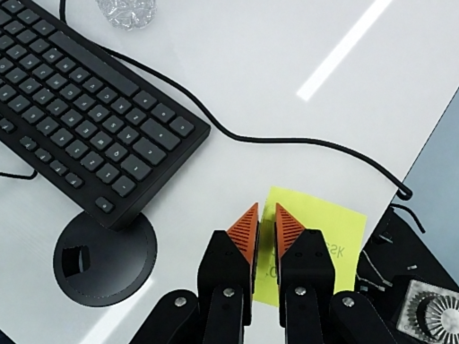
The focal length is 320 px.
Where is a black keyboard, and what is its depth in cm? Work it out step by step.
Pixel: (75, 95)
Edges: (27, 163), (106, 51)
Apparent size = sqrt((106 - 27)**2 + (163 - 51)**2) = 137 px
Real size ~ 13.5 cm
Distance from the camera = focal length * real size / apparent size = 320 * 13.5 / 137 = 31.5 cm
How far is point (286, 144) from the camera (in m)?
0.323
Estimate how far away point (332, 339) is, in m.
0.125
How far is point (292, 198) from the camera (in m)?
0.218
